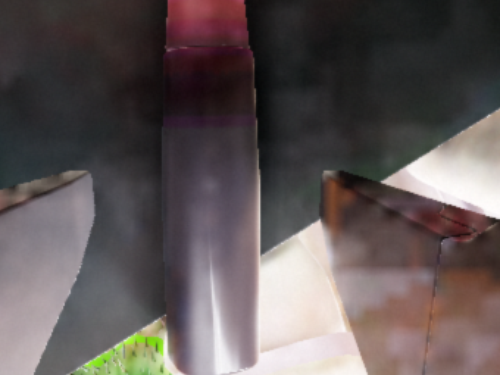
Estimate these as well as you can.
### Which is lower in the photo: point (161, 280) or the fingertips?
Point (161, 280).

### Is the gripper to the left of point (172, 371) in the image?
No.

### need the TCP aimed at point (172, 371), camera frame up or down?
Down.

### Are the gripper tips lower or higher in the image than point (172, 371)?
Higher.

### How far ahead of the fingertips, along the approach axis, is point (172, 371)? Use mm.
248 mm.

